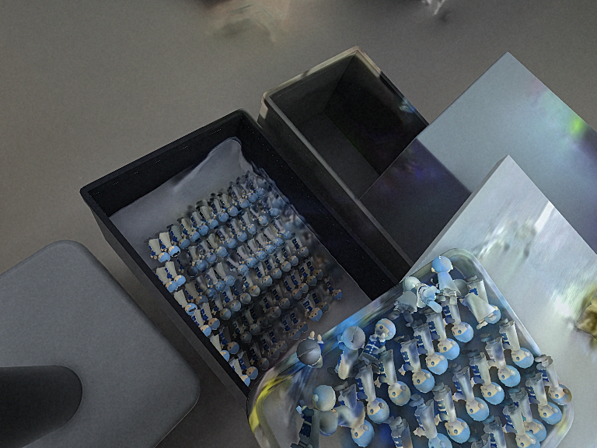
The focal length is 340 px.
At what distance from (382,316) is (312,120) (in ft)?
2.75

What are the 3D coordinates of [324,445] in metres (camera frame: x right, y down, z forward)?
(0.027, 0.231, 0.358)

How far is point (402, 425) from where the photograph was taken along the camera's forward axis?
361mm

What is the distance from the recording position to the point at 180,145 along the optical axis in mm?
729

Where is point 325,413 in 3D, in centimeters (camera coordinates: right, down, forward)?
(2.6, 18.3, 33.2)

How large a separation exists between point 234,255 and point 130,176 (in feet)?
0.89

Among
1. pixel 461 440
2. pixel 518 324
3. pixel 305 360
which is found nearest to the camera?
pixel 305 360

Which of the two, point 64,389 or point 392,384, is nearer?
point 392,384

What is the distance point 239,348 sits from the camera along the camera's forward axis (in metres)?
0.73

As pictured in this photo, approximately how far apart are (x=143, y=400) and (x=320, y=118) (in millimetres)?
930

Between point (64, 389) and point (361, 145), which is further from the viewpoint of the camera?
point (361, 145)

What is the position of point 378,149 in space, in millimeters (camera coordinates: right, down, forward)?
(249, -232, 1071)

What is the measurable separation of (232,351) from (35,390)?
0.32 metres

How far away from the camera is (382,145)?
104.9 cm

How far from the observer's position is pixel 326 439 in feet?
1.18

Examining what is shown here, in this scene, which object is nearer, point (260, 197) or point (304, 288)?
point (304, 288)

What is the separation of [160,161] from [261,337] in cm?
43.5

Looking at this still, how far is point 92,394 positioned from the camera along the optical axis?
73.1 cm

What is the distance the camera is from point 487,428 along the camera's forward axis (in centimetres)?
39.3

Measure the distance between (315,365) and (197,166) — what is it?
0.60 m

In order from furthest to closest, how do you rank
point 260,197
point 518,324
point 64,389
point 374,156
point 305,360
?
point 374,156 → point 260,197 → point 64,389 → point 518,324 → point 305,360

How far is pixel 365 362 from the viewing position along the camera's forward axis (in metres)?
0.39

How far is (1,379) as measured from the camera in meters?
0.46
